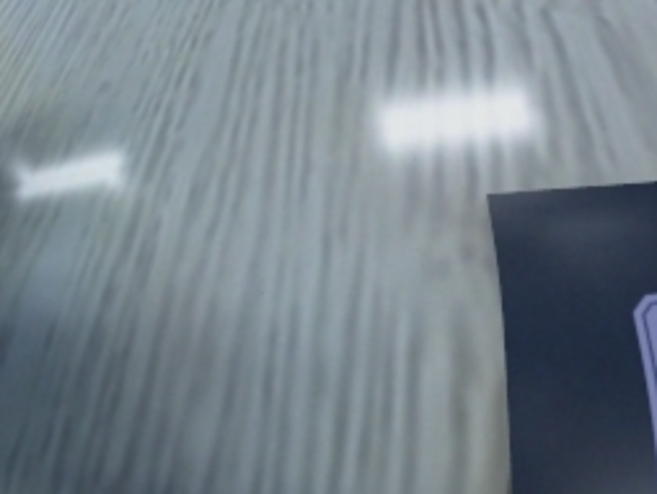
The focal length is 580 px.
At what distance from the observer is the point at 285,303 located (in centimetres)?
9.2

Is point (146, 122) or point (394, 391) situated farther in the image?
point (146, 122)

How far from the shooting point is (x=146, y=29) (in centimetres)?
15.2

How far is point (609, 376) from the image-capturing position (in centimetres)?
7.1

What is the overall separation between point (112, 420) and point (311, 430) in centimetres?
3.4

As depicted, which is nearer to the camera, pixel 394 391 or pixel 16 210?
pixel 394 391

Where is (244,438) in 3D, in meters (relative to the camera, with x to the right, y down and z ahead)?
(-0.012, 0.028, 0.081)

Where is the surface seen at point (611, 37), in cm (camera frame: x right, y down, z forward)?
(6.3, -4.5, 11.1)

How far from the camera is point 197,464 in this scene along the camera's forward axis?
0.079 meters

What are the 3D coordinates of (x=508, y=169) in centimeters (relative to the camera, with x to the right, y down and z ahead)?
(3.2, -1.4, 9.7)

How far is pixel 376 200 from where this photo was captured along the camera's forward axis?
10.0 cm

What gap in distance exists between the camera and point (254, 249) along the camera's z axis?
0.099 metres

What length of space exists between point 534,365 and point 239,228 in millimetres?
56

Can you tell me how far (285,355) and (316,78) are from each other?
6.3 cm

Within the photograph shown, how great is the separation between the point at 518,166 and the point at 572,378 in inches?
1.57

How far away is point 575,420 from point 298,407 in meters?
0.039

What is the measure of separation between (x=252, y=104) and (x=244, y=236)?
0.115ft

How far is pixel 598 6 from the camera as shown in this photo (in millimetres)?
117

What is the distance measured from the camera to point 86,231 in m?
0.111

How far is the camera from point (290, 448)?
0.078m

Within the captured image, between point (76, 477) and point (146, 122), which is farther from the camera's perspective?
point (146, 122)
